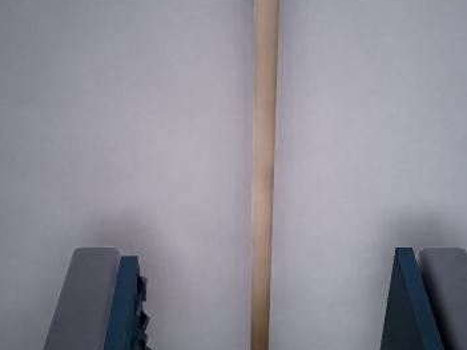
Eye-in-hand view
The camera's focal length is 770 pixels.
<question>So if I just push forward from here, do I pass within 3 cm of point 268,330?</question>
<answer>yes</answer>
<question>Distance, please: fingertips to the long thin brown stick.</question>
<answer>approx. 1.6 cm</answer>
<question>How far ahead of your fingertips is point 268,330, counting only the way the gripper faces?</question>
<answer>approx. 1.2 cm</answer>
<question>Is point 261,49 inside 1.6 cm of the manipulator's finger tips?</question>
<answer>no</answer>
